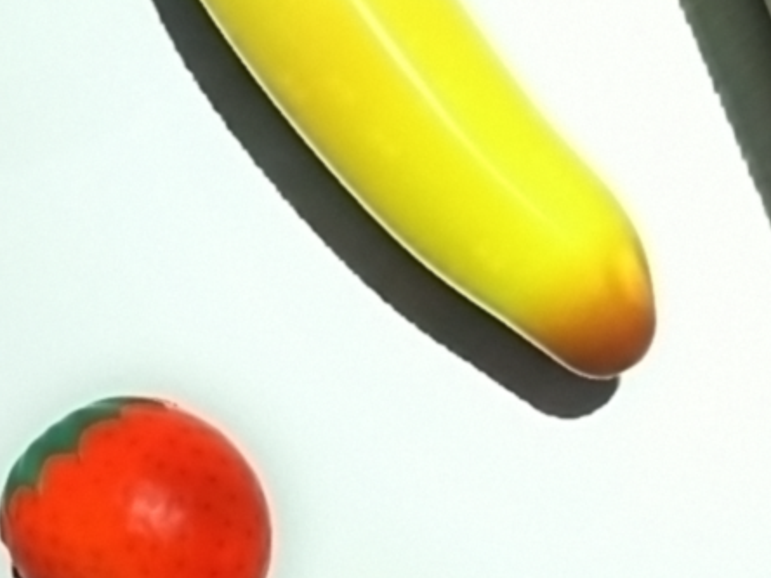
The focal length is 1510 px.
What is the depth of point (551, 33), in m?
0.28
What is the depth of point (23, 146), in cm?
28.3
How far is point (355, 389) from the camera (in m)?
0.28
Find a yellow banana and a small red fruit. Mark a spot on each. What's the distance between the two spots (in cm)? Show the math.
Yellow banana: pixel (403, 94), depth ≈ 24.0 cm
Small red fruit: pixel (101, 511), depth ≈ 24.1 cm
Gap across the image ≈ 8.2 cm
Depth gap = 24.1 − 24.0 = 0.1 cm
Distance = √(gap across the image² + depth gap²) = √(8.2² + 0.1²) = 8.2 cm
